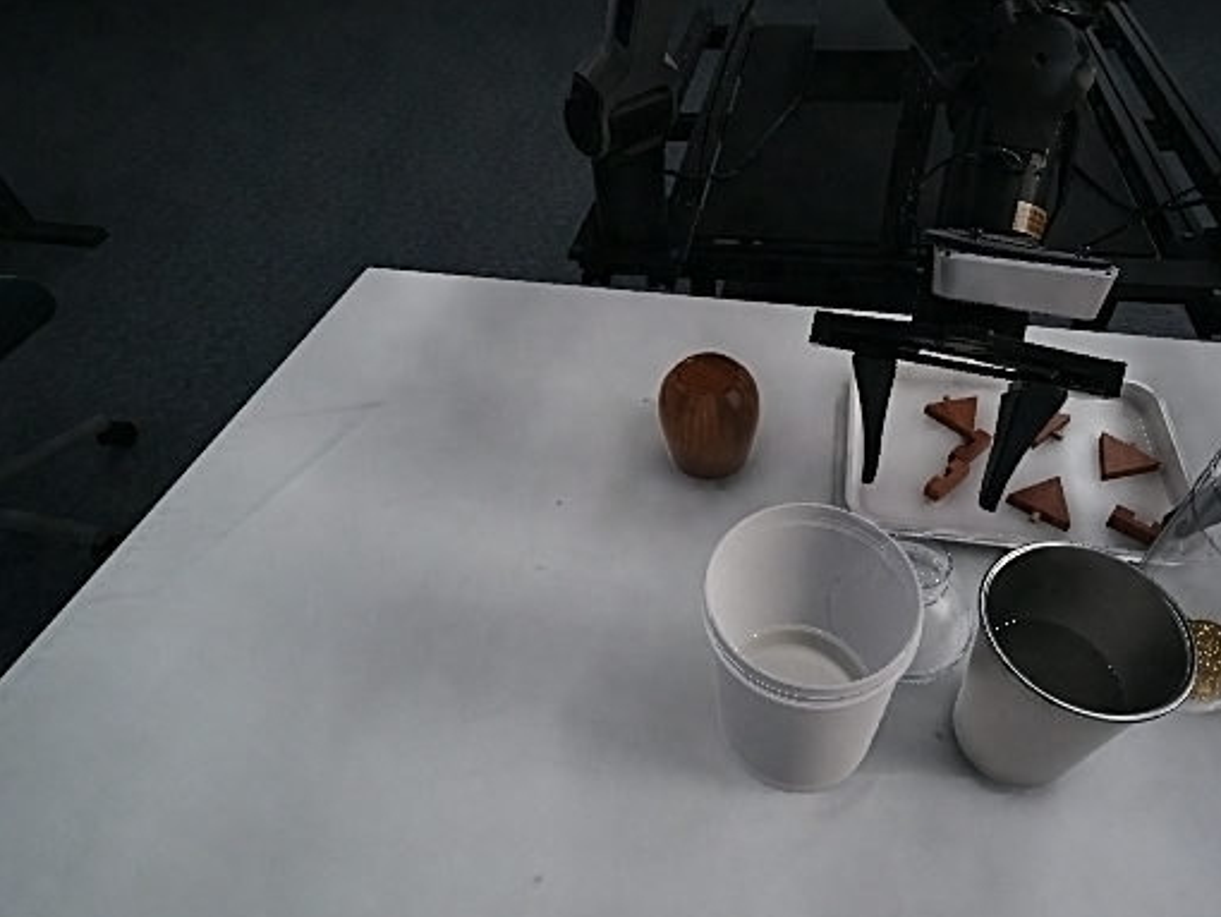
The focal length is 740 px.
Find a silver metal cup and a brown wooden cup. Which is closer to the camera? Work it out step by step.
Silver metal cup: at (1092, 650), depth ~ 38.4 cm
Brown wooden cup: at (700, 403), depth ~ 51.4 cm
Depths: 38.4 < 51.4
Answer: silver metal cup
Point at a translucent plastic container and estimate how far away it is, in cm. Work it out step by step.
Position in the image: (822, 654)
Edge pixels: (812, 502), (812, 792)
Size in the image = 792 - 502 = 290 px
Physical size ~ 15.7 cm
Distance = focal length * physical size / size in the image = 740 * 15.7 / 290 = 40.1 cm
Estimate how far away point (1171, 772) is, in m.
0.403
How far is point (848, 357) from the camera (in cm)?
65.2
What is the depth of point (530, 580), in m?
0.514
